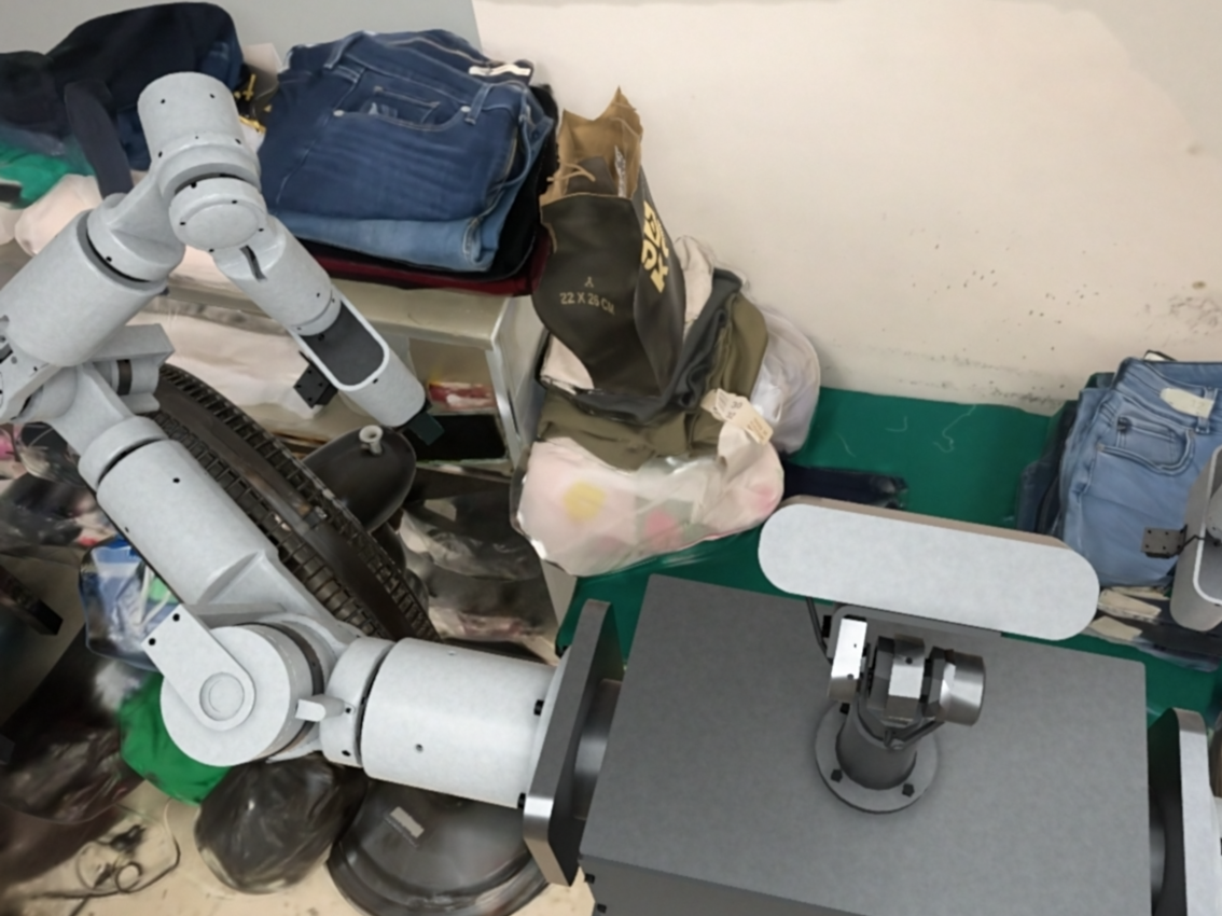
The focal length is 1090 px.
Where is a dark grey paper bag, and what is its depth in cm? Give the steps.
Position in the image: (622, 269)
Endpoints: (561, 123), (638, 395)
Size in pixels = sqrt((638 - 561)^2 + (395 - 123)^2) = 283 px
Actual size ≈ 32.3 cm
Depth = focal length * actual size / size in pixels = 1090 * 32.3 / 283 = 124.4 cm
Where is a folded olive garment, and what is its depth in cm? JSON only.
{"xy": [639, 448], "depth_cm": 129.0}
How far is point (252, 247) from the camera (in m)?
0.727
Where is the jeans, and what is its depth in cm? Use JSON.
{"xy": [358, 122], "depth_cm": 113.5}
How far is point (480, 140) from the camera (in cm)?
112.8
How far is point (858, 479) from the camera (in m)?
1.459
